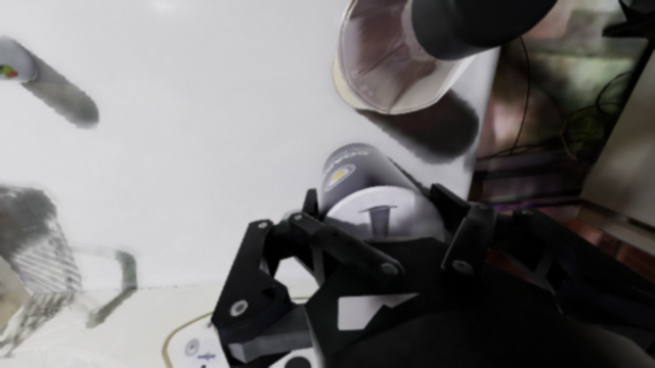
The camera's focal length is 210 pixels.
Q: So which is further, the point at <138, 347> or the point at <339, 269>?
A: The point at <138, 347>
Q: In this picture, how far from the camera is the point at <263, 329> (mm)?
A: Approx. 66 millimetres
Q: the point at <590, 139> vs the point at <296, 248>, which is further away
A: The point at <590, 139>
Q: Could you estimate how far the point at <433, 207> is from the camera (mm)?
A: Approx. 128 millimetres
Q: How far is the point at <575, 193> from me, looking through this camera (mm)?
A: Approx. 1105 millimetres
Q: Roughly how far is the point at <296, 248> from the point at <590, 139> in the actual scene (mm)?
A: Approx. 1824 millimetres
